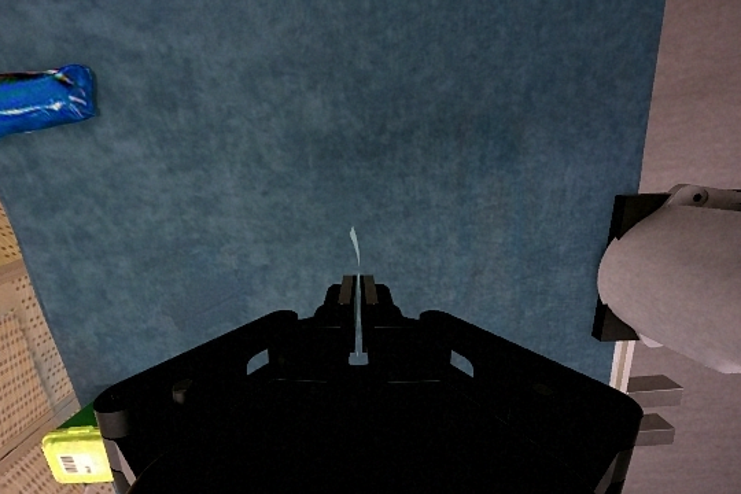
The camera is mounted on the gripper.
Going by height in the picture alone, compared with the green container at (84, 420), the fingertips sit higher.
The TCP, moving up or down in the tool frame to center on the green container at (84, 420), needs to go 9.1 inches down.
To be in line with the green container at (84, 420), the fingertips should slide 12.9 inches left.
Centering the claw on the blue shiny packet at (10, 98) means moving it 13.4 inches left and 5.1 inches up.
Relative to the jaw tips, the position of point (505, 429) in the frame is lower.
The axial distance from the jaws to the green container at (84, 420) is 5.7 inches.
